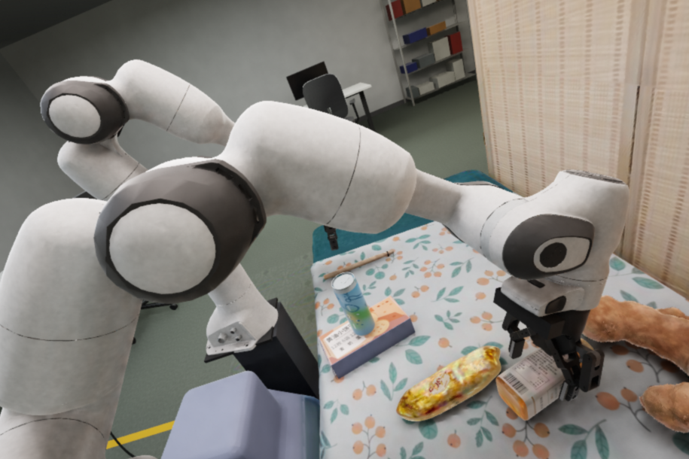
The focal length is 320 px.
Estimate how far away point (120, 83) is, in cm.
57.4
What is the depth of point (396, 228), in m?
1.118
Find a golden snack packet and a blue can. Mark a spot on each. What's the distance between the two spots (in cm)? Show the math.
Golden snack packet: pixel (443, 390), depth ≈ 55.5 cm
Blue can: pixel (354, 315), depth ≈ 66.9 cm
Difference in the image plane ≈ 18.0 cm
Depth difference = 66.9 − 55.5 = 11.4 cm
Total distance = √(difference in the image plane² + depth difference²) = √(18.0² + 11.4²) = 21.3 cm
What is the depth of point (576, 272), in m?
0.409
